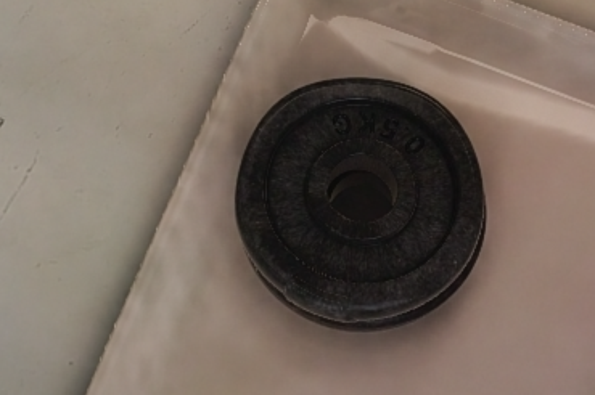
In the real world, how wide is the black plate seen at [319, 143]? 9.1cm
